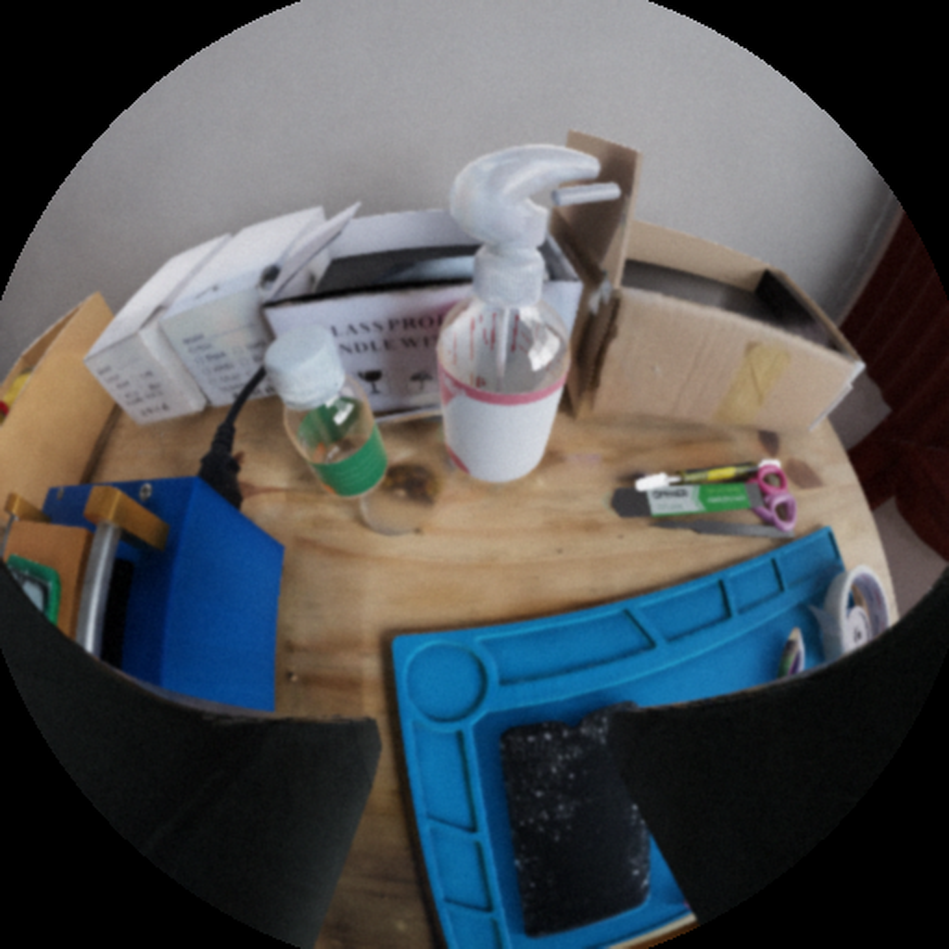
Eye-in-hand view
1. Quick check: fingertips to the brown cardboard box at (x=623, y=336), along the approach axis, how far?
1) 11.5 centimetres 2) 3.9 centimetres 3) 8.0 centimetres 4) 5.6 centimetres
1
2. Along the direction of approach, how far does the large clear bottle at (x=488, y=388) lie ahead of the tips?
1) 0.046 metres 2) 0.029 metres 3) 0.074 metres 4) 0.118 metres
3
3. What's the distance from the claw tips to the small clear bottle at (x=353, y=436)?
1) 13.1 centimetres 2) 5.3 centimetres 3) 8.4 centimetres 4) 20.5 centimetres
1
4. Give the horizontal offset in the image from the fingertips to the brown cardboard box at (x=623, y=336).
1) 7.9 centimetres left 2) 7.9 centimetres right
2
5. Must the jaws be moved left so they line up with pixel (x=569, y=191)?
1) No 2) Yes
1
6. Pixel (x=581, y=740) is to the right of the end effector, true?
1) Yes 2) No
1
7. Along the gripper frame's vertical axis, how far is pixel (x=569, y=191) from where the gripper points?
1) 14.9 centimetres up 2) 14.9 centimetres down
1
